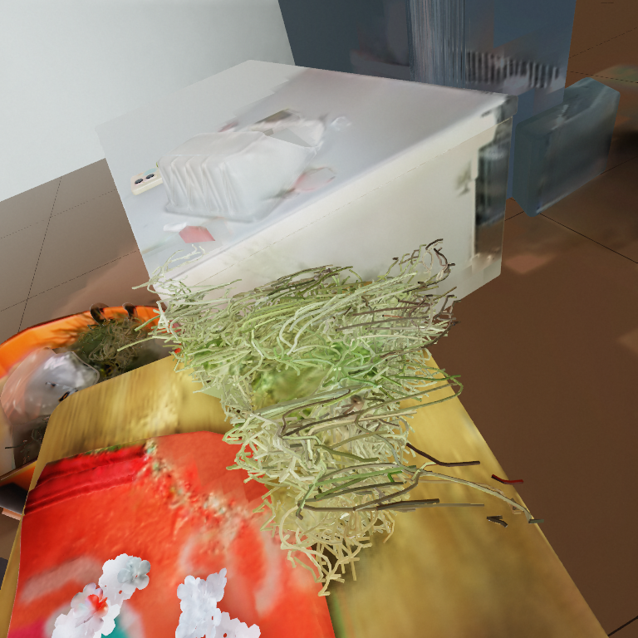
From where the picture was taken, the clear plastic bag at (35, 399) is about 75 centimetres away.
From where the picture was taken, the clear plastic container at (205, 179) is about 62 centimetres away.
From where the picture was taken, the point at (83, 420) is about 44 centimetres away.
